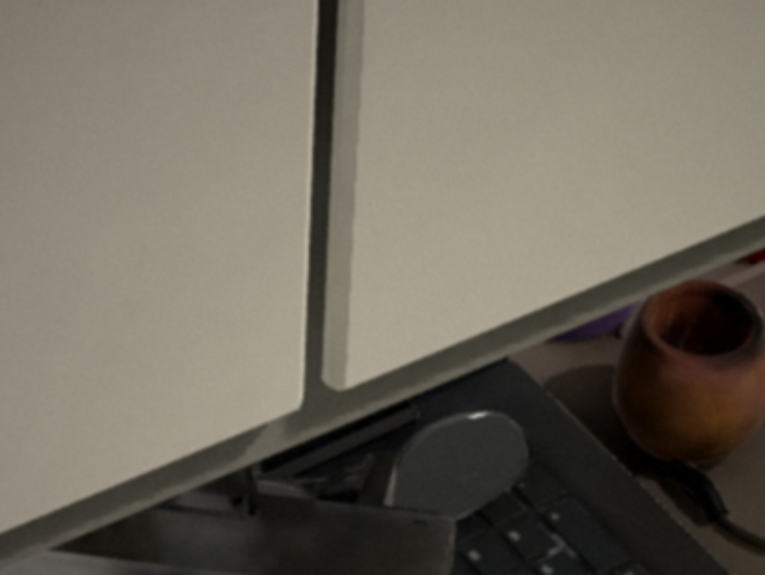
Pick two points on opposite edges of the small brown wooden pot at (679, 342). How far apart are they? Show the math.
True size ~ 6.4 cm
Edges: (677, 458), (710, 281)
Size in pixels = sqrt((710 - 677)**2 + (458 - 281)**2) = 180 px
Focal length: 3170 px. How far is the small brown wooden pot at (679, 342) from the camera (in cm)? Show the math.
Depth = focal length * true size / size in pixels = 3170 * 6.4 / 180 = 112.7 cm
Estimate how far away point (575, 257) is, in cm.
57.6
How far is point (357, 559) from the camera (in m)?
0.867
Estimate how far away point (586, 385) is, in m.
1.174
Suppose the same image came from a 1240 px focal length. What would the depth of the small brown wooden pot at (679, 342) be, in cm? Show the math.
Depth = focal length * true size / size in pixels = 1240 * 6.4 / 180 = 44.1 cm
